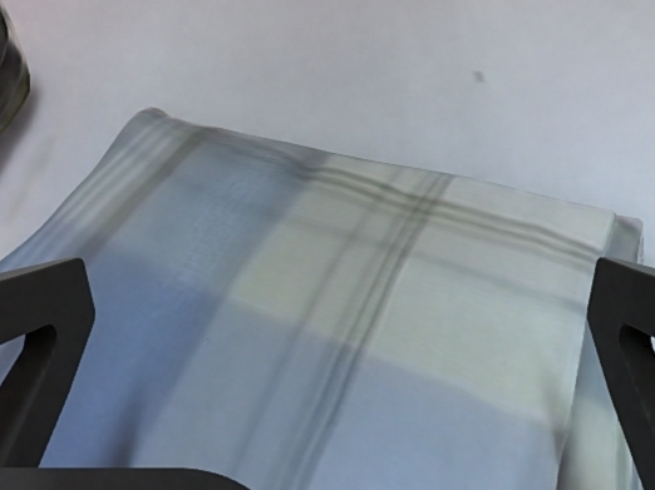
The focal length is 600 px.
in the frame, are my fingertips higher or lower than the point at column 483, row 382 The fingertips are higher in the frame.
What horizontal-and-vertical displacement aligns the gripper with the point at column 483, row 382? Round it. 4 centimeters right and 4 centimeters down.
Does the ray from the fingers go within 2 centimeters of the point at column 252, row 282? no
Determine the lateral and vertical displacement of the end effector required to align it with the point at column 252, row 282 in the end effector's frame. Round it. The gripper should go 3 centimeters left and 3 centimeters down.
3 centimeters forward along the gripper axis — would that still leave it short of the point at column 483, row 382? no
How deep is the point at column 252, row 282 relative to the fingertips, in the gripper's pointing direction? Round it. 5 centimeters more.
